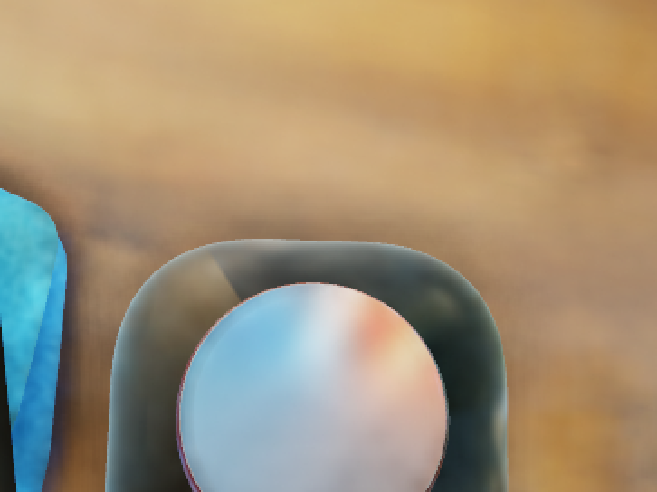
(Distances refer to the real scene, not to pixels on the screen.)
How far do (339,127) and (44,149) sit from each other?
1.03 inches

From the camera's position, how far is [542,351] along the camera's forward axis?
0.387 ft

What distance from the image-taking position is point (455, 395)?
8.3 centimetres

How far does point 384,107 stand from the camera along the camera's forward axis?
122 millimetres

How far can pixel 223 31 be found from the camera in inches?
4.82

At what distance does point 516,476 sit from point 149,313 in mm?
42

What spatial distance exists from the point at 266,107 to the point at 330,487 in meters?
0.058

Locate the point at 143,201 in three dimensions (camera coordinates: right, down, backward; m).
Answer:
(-0.016, -0.004, -0.119)

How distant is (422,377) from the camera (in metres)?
0.070

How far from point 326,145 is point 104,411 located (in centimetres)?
3.0

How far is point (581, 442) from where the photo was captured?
0.117m

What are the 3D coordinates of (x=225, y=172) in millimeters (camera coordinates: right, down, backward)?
(-9, -6, -120)

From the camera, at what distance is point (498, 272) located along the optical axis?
11.9 cm

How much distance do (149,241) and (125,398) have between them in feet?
0.108

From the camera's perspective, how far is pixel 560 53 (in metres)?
0.123

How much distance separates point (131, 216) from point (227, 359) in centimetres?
5.1

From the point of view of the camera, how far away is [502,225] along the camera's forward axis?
120mm

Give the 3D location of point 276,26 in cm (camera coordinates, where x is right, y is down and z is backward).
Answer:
(-0.5, -2.0, -12.3)
